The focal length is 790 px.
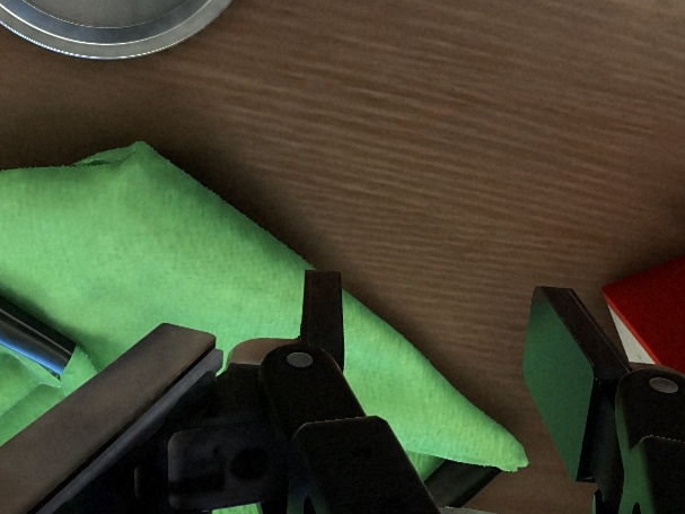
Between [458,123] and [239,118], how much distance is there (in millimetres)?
71

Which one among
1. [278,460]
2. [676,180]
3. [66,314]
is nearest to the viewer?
[278,460]

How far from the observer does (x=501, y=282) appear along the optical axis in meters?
0.29

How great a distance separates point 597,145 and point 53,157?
0.585 ft

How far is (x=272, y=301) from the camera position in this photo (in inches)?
10.34

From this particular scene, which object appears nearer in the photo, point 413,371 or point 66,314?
point 66,314

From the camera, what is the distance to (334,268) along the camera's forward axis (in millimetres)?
280

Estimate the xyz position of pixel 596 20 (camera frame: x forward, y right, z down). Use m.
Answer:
(0.246, 0.078, -0.073)

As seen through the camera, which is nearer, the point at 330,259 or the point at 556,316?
the point at 556,316

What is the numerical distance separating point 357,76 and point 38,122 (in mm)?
102

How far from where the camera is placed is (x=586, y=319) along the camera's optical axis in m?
0.15

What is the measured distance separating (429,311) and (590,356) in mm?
154

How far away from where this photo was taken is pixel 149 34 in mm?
231

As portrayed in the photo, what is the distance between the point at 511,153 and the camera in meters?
0.27

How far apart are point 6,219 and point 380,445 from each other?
17.5cm

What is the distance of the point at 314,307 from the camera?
0.15 metres

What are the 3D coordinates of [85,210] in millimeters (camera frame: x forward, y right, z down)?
(228, -76, -14)

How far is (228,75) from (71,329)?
0.10 m

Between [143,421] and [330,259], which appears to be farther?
[330,259]

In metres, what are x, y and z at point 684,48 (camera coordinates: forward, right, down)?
(0.253, 0.106, -0.066)

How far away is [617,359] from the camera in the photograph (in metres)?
0.14

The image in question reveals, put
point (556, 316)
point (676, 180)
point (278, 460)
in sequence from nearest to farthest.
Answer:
point (278, 460), point (556, 316), point (676, 180)

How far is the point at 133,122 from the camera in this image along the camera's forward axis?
24.7 centimetres
